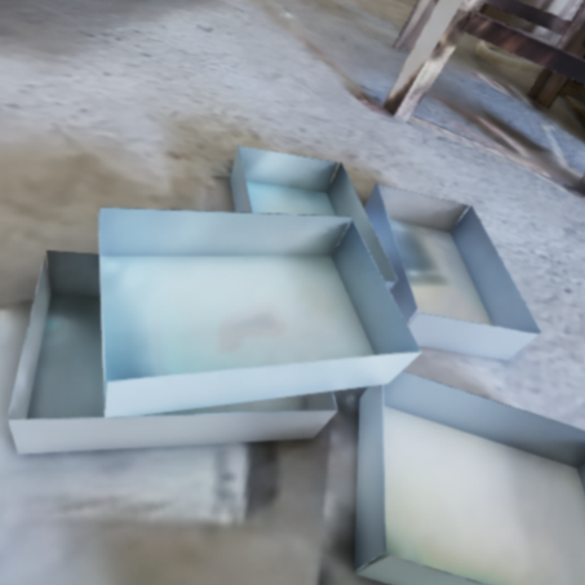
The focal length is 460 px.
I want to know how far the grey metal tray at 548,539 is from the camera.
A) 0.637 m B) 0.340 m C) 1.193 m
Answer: B
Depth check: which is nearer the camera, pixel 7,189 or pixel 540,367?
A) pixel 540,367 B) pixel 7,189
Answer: B
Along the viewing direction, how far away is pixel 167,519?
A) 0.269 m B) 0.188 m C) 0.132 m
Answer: A
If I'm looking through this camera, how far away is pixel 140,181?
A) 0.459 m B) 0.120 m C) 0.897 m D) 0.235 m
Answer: A
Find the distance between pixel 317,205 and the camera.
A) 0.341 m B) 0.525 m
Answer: B
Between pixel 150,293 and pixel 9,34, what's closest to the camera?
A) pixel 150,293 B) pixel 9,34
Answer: A
